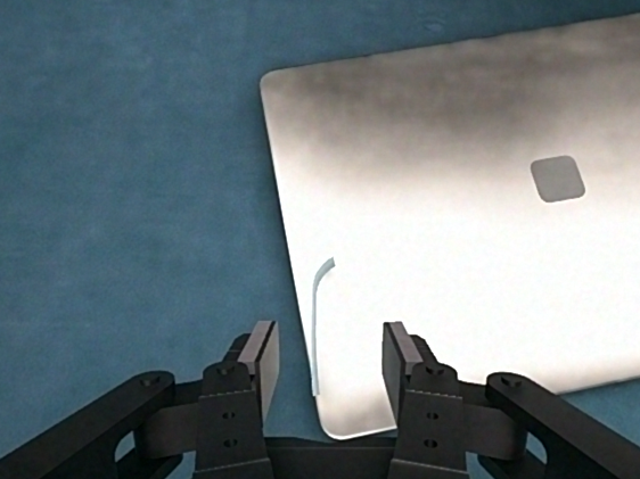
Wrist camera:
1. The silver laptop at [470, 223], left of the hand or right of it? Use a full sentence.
To line up with the silver laptop at [470, 223], the gripper must shift right.
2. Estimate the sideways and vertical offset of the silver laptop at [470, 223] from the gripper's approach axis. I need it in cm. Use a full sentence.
To center the silver laptop at [470, 223] on the tool axis, the gripper moves 7.5 centimetres to the right and 3.6 centimetres up.
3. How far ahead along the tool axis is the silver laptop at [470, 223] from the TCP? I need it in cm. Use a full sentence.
The gripper's remaining advance to be level with the silver laptop at [470, 223] is 8.4 centimetres.
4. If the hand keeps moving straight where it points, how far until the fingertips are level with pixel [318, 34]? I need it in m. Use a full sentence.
The forward distance from the fingertips along the approach axis to pixel [318, 34] is 0.168 metres.
